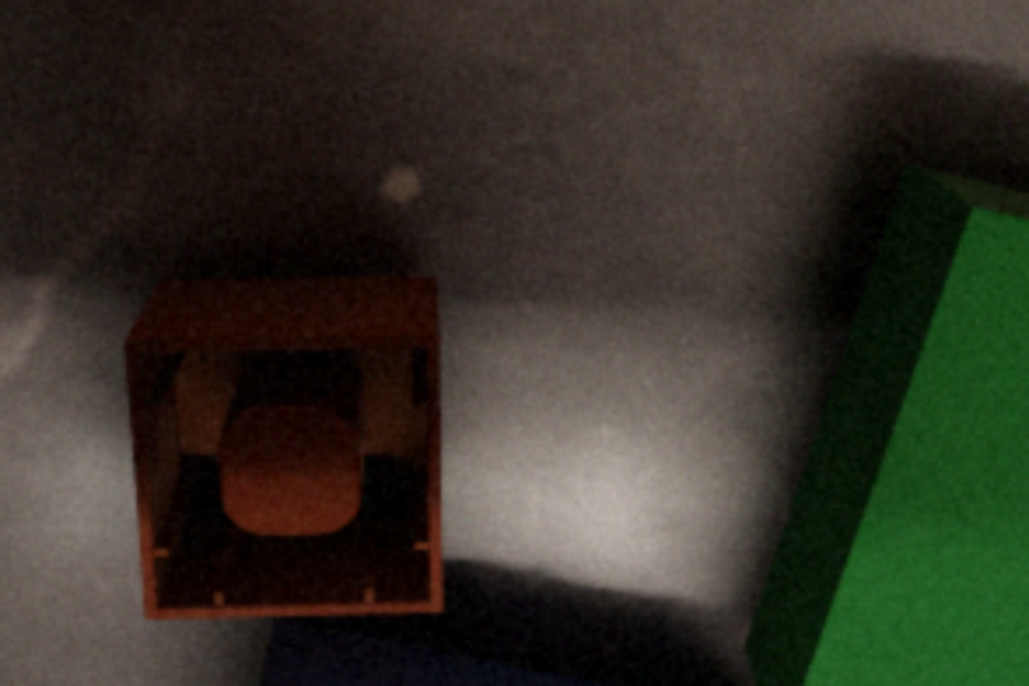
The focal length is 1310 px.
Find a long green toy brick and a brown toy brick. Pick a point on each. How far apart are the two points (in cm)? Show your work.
Long green toy brick: at (995, 547), depth ≈ 13.9 cm
Brown toy brick: at (320, 498), depth ≈ 13.9 cm
Gap across the image ≈ 7.2 cm
Depth gap = 13.9 - 13.9 = 0.0 cm
Distance = sqrt(gap across the image^2 + depth gap^2) = sqrt(7.2^2 + 0.0^2) = 7.2 cm
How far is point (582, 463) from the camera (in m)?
0.16
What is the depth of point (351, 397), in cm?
14.3
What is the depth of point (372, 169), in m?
0.15
